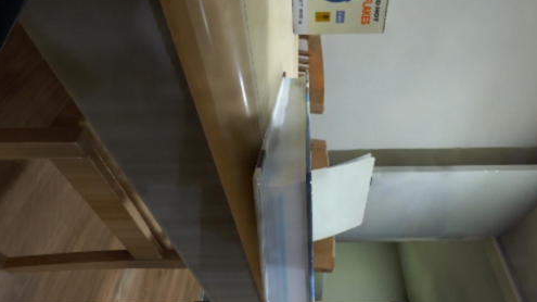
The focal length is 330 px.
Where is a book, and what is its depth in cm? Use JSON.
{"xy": [290, 146], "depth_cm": 20.3}
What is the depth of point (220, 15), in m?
0.13
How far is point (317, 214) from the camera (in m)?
0.65
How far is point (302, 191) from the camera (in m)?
0.16
